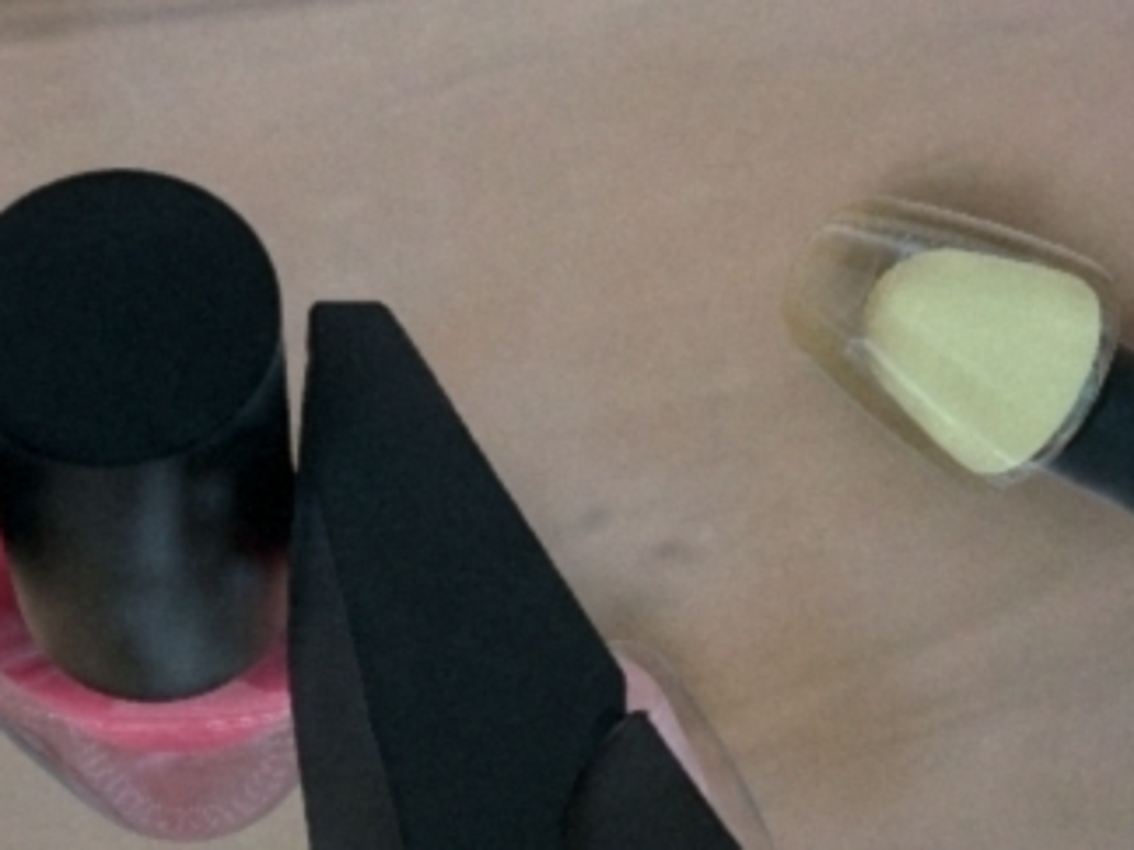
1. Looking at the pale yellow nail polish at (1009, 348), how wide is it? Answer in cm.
3.3 cm.
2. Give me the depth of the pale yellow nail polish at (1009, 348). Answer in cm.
20.2 cm.
